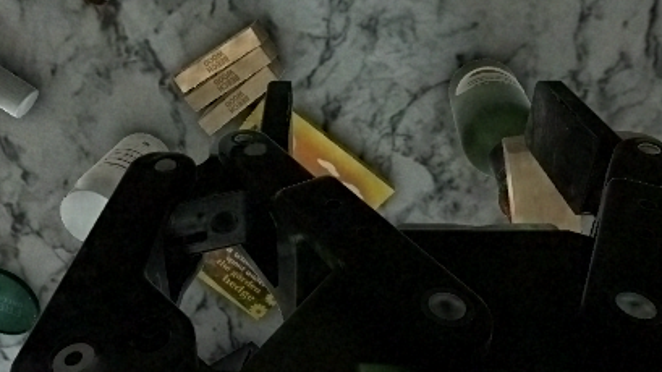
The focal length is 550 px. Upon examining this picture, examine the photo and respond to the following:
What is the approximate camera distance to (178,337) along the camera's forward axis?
76mm

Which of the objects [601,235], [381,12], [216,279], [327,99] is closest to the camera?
[601,235]

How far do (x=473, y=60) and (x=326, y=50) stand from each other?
0.354 ft

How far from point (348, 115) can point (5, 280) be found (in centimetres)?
39.8

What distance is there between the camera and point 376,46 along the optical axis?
1.311ft

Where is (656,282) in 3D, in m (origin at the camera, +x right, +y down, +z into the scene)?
(0.046, 0.013, 0.083)

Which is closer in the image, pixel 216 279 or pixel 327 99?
pixel 327 99

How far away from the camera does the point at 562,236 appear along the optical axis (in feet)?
0.330

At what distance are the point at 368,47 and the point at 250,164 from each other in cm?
31.0

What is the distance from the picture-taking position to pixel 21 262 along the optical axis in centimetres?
54.8

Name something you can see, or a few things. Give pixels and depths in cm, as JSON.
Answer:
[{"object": "wooden block", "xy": [188, 73], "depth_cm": 39.9}]

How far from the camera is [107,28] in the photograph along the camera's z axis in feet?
1.362

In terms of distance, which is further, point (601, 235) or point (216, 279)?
point (216, 279)

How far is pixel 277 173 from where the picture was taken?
0.355 feet

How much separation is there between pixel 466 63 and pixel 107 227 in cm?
34.4

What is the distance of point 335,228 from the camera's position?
8.9 cm

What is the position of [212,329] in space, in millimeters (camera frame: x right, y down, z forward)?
(-119, 139, 559)

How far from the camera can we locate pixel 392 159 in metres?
0.444
